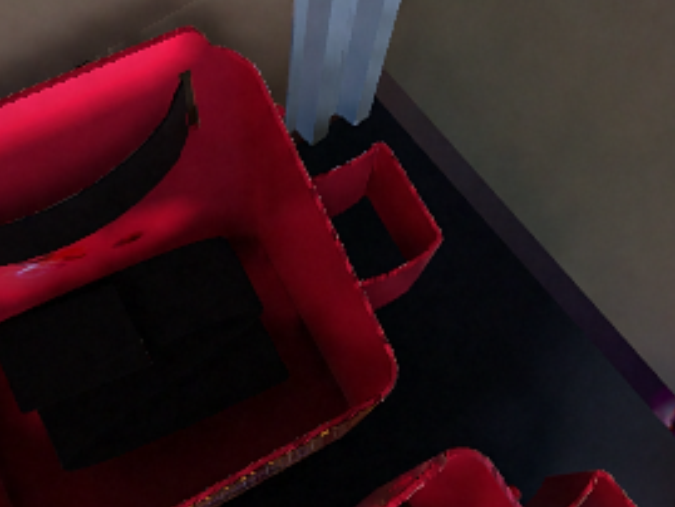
(1) Measure the red caddy at (114, 402) to the spot at (31, 473), straight line.
Solution: around 8.2 cm
(2) Ranking the spot at (31, 473) and the spot at (455, 498) by distance from the camera, which comes out farther?
Solution: the spot at (31, 473)
(3) Tell me how far it is between the spot at (442, 116) and the spot at (58, 141).
Solution: around 21.5 cm
(4) Can you tell me which is farther away, the spot at (41, 94) or the red caddy at (114, 402)?
Solution: the red caddy at (114, 402)
(5) Distance of the spot at (111, 114) from the lens?
Solution: around 23.7 cm
(6) what depth is the spot at (242, 159) at
Solution: around 30.3 cm
(7) Give me the depth of the spot at (442, 116).
Solution: around 39.7 cm
